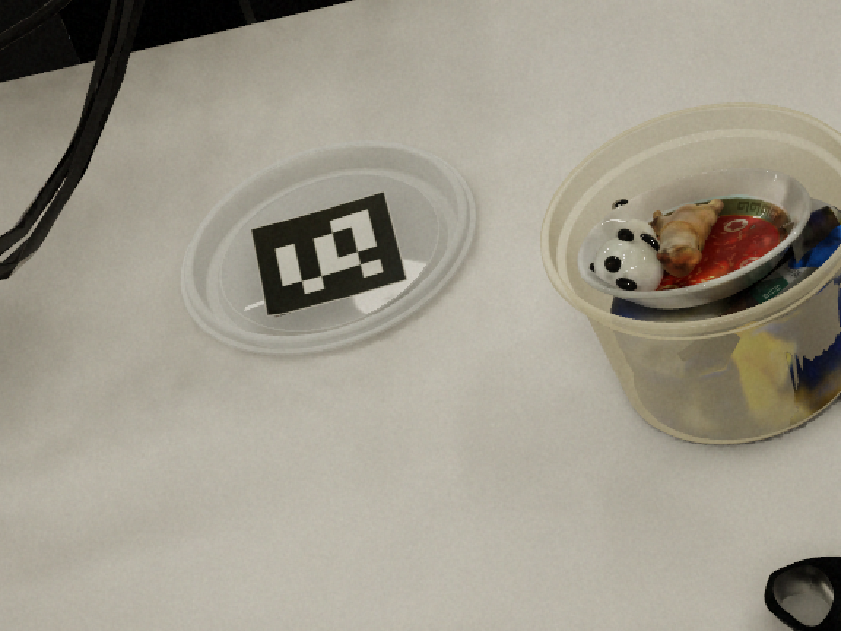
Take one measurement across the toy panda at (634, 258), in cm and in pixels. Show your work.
Physical size ≈ 2.3 cm
Endpoints: (610, 239), (661, 281)
Size in the image = √((661 - 610)² + (281 - 239)²) = 66 px
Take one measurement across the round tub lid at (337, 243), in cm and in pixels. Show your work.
Physical size ≈ 12.1 cm
Endpoints: (184, 305), (471, 190)
Size in the image = √((471 - 184)² + (305 - 190)²) = 309 px
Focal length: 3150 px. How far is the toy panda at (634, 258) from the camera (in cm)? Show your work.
Distance = focal length × physical size / size in the image = 3150 × 2.3 / 66 = 109.8 cm
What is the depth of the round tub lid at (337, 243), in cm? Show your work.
Distance = focal length × physical size / size in the image = 3150 × 12.1 / 309 = 123.3 cm
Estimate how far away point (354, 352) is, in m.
1.199
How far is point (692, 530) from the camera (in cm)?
108.3
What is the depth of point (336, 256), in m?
1.234
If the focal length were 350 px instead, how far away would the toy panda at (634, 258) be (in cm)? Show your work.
Distance = focal length × physical size / size in the image = 350 × 2.3 / 66 = 12.2 cm
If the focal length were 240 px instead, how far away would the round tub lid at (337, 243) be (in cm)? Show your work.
Distance = focal length × physical size / size in the image = 240 × 12.1 / 309 = 9.4 cm
